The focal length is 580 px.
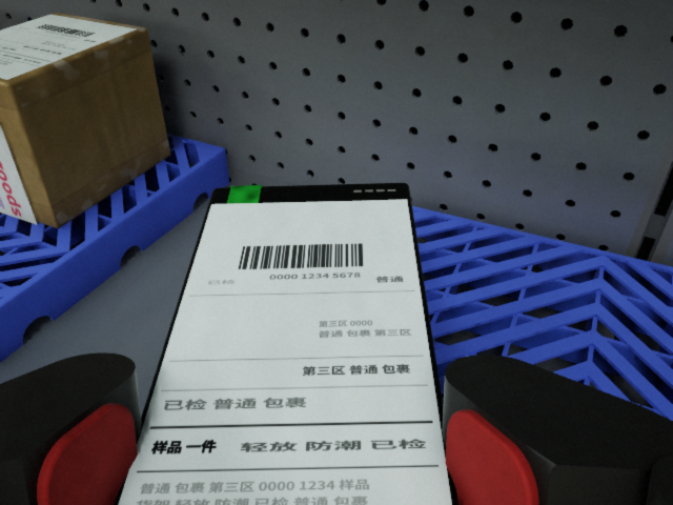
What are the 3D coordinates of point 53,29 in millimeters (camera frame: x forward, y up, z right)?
(367, 141, -179)

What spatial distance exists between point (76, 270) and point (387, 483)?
0.859ft

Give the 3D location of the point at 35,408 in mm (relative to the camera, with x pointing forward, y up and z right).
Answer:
(131, -35, -68)

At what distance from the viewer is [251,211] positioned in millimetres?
227

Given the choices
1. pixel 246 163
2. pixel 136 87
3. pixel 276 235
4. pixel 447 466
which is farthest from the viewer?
pixel 246 163

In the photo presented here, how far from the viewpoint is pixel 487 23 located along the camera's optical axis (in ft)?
1.00

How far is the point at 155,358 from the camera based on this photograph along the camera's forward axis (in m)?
0.31

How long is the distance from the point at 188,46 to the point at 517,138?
0.23 meters

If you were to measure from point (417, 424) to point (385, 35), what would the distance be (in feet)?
0.82

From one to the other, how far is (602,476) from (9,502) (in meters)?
0.12

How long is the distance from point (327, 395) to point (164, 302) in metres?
0.21

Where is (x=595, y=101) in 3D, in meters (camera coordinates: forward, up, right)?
(0.303, 0.079, 0.135)

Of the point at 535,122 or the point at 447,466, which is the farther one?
the point at 535,122

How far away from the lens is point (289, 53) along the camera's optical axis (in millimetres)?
370

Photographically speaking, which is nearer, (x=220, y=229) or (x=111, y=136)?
(x=220, y=229)

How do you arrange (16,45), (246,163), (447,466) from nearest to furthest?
(447,466) → (16,45) → (246,163)

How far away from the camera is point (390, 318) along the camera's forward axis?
0.18 metres

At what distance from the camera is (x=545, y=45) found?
299mm

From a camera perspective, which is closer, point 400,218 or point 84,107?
point 400,218

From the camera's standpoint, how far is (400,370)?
0.542 feet

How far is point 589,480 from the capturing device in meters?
0.11

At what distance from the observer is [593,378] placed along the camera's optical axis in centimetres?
26.2

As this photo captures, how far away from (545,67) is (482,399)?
22.8cm
